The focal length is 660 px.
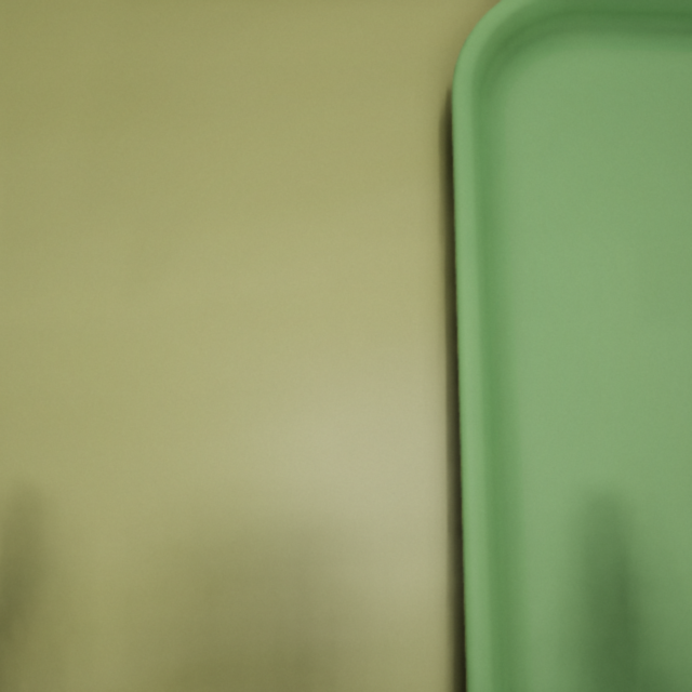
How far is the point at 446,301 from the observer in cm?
11.6

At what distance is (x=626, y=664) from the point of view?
97 mm

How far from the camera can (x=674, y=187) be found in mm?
120

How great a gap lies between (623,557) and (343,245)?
0.069 metres

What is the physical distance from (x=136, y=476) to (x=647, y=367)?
0.283ft

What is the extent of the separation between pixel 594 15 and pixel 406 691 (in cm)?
12.5

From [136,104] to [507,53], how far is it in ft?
0.236

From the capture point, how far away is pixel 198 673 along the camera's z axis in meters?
0.099

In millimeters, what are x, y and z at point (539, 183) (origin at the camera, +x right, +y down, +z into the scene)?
(35, -30, 120)

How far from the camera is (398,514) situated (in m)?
0.106

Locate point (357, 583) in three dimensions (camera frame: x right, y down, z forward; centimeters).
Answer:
(0.2, 3.7, 10.3)

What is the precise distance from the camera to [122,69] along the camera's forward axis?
0.129 meters

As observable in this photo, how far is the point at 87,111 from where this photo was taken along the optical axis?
0.126 metres

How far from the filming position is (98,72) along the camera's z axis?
12.9 cm

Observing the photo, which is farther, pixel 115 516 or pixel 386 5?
pixel 386 5

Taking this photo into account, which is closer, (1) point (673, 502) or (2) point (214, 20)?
(1) point (673, 502)

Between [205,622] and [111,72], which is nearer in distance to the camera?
[205,622]

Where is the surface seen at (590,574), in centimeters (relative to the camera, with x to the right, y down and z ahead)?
(3.8, 3.5, 10.1)

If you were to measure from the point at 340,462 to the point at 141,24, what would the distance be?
9.6cm

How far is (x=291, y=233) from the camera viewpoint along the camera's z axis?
0.119 m

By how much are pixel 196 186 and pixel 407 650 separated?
8.7 centimetres
